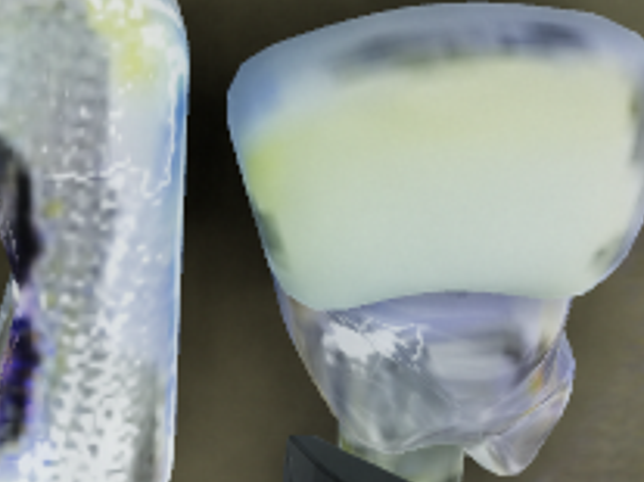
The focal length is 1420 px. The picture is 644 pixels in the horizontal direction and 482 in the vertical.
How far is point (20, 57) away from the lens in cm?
17.3

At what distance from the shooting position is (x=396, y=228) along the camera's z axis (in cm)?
18.5

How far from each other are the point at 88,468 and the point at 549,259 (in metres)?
0.068

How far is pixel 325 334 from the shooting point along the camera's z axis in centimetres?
20.4

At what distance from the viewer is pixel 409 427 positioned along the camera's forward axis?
0.204 metres

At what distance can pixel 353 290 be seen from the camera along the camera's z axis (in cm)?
19.0

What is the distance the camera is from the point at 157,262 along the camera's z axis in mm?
188

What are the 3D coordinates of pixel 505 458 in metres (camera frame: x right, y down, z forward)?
(0.027, 0.032, 0.217)

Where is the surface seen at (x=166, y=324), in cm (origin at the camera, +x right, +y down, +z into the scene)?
(-2.1, 1.1, 19.3)

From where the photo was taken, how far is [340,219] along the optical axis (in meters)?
0.183

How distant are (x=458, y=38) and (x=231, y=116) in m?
0.030

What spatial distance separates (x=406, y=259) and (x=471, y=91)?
0.074ft

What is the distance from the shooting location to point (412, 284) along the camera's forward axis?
0.629 ft
